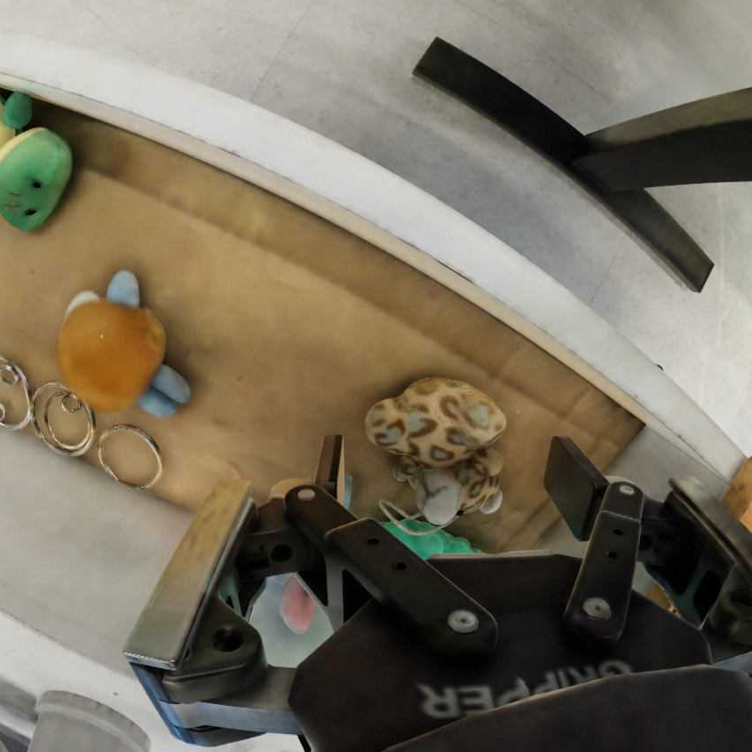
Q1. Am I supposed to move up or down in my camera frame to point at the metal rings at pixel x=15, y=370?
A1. Up, in the camera frame.

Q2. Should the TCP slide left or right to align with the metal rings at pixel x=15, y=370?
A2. From what I can see, left.

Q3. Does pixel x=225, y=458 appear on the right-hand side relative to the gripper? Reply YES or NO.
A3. NO

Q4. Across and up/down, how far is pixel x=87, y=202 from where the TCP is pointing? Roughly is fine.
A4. 14 cm left and 10 cm up, then it's aligned.

